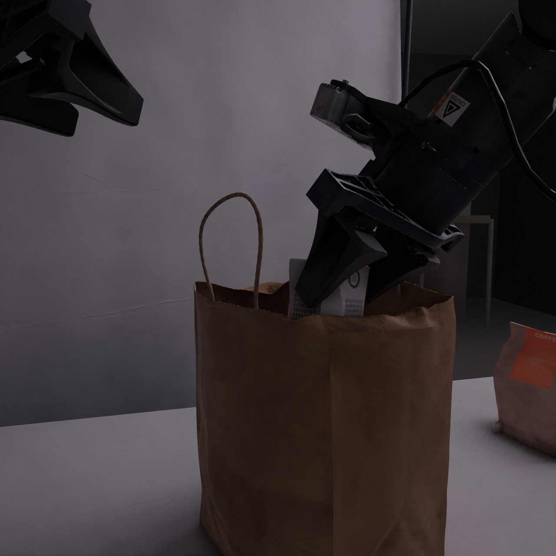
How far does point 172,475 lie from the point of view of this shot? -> Its depth is about 592 millimeters.
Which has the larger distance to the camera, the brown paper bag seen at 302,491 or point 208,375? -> That would be point 208,375.
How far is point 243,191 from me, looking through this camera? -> Point 243,191 sits about 1055 millimeters away.
